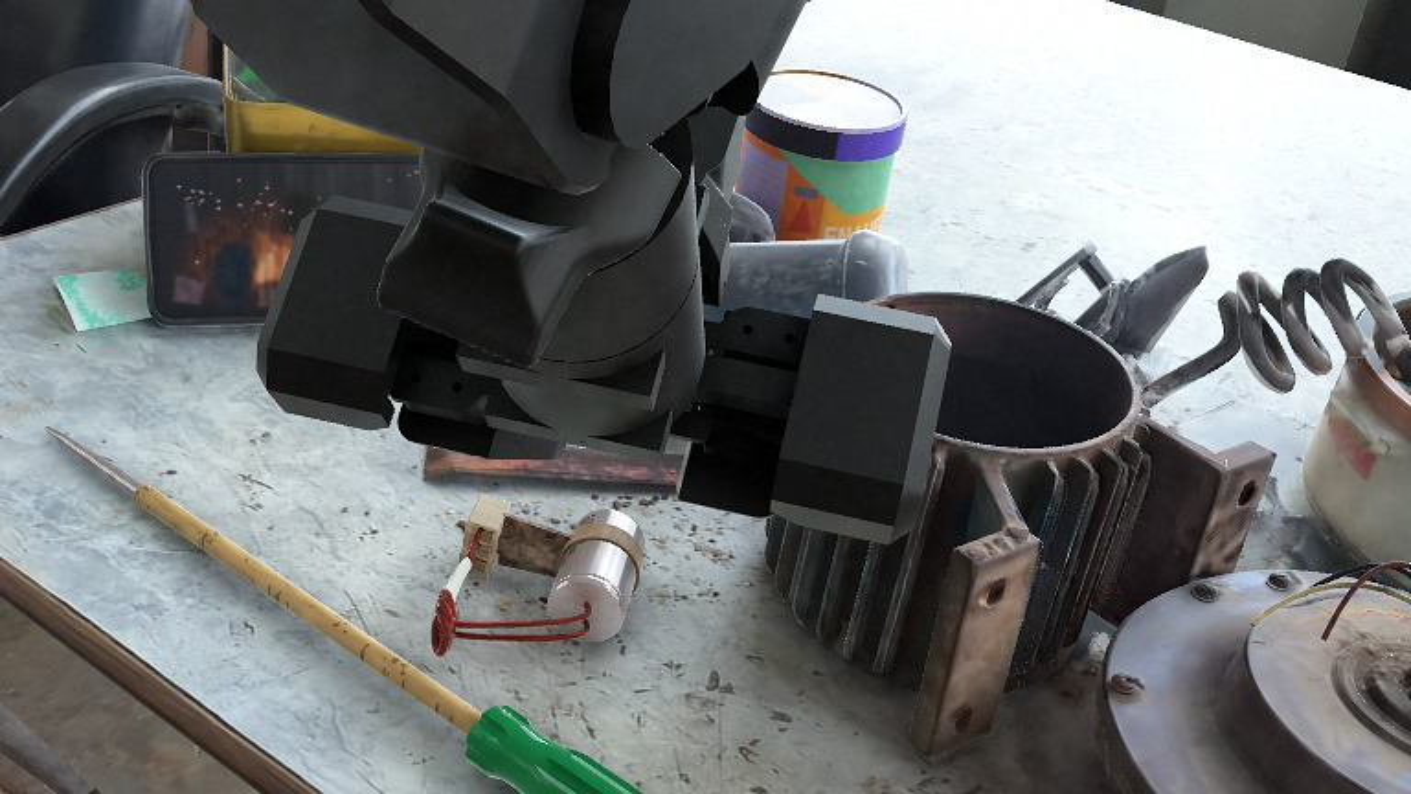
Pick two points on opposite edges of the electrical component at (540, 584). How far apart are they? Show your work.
Real size ≈ 6.6 cm
Opposite edges: (452, 574), (631, 595)
Size in pixels = sqrt((631 - 452)^2 + (595 - 574)^2) = 180 px
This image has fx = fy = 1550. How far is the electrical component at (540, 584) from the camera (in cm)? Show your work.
Depth = focal length * real size / size in pixels = 1550 * 6.6 / 180 = 56.8 cm
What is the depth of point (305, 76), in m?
0.27
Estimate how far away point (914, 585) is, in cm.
55.8
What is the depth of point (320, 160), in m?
0.75
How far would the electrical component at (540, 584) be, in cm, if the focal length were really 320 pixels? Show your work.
Depth = focal length * real size / size in pixels = 320 * 6.6 / 180 = 11.7 cm
